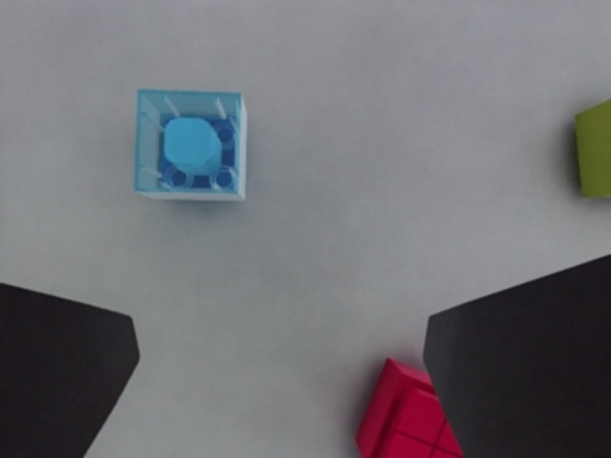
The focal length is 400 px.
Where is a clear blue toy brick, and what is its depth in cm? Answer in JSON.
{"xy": [178, 128], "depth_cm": 12.3}
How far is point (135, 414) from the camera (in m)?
0.142
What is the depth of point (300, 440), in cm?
14.4
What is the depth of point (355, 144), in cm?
15.0
